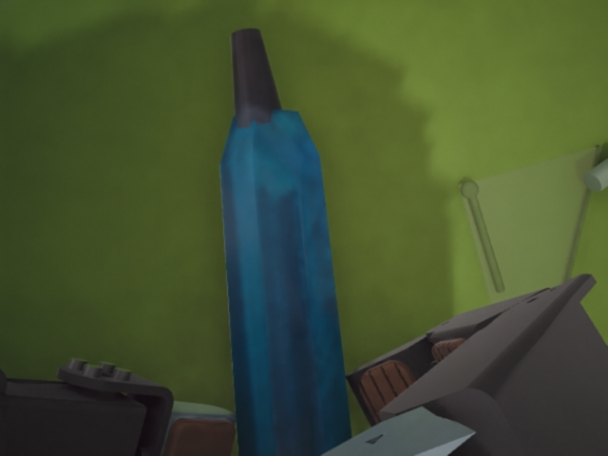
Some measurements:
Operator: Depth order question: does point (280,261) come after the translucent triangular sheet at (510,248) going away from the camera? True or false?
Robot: false
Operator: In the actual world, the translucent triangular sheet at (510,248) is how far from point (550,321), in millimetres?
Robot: Best guess: 110 mm.
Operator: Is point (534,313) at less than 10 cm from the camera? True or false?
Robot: true
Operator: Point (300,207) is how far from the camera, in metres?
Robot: Point (300,207) sits about 0.13 m away.
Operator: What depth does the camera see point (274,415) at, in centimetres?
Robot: Approximately 13 cm.
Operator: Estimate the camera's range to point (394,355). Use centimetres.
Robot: The camera is 13 cm from point (394,355).
